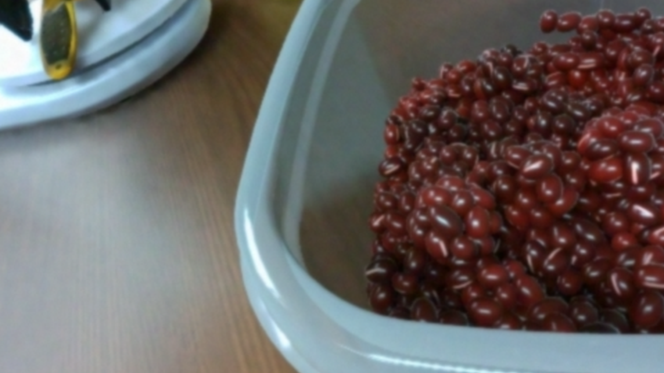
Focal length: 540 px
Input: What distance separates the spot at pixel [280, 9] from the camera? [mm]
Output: Looks like 338 millimeters.
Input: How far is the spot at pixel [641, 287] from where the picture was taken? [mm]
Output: Around 107 millimeters.
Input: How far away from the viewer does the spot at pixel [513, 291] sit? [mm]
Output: 116 millimeters, roughly.
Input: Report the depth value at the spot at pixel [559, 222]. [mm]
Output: Close to 128 millimeters.
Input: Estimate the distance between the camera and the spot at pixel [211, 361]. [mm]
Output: Somewhere near 167 millimeters.
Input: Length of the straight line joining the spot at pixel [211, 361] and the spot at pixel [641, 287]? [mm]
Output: ~118 millimeters
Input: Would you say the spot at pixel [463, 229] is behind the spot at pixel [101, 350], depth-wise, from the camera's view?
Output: No
